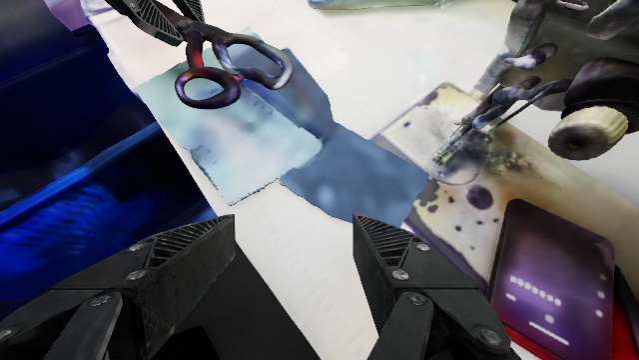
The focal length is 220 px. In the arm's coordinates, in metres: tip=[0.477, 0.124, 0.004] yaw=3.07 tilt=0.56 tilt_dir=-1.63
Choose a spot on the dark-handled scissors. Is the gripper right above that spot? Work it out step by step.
Dark-handled scissors: at (219, 42)
Spot straight below the gripper: (311, 247)
Error right in the picture ≈ -0.106 m
Error up in the picture ≈ 0.218 m
Picture right, in the arm's axes = (cos(yaw), sin(yaw)) = (cos(3.07), sin(3.07)) = (-0.997, 0.072)
Picture up, in the arm's axes = (-sin(yaw), cos(yaw)) = (-0.072, -0.997)
Move = error right · picture right + error up · picture up = -0.106 · (-0.997, 0.072) + 0.218 · (-0.072, -0.997) = (0.090, -0.225) m
Target = tip + move = (0.477, 0.124) + (0.090, -0.225) = (0.567, -0.101) m
Distance to move = √(0.090² + (-0.225)²) = 0.242 m
Lined up (within 0.02 m)? 0.242 ≥ 0.02, so no
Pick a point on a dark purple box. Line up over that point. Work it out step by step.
Dark purple box: at (573, 309)
Spot straight below the gripper: (311, 247)
Error right in the picture ≈ 0.224 m
Error up in the picture ≈ -0.053 m
Picture right, in the arm's axes = (cos(yaw), sin(yaw)) = (cos(3.07), sin(3.07)) = (-0.997, 0.072)
Picture up, in the arm's axes = (-sin(yaw), cos(yaw)) = (-0.072, -0.997)
Move = error right · picture right + error up · picture up = 0.224 · (-0.997, 0.072) + (-0.053) · (-0.072, -0.997) = (-0.220, 0.069) m
Target = tip + move = (0.477, 0.124) + (-0.220, 0.069) = (0.257, 0.193) m
Distance to move = √((-0.220)² + 0.069²) = 0.231 m
Lined up before moving (within 0.02 m)? 0.231 ≥ 0.02, so no
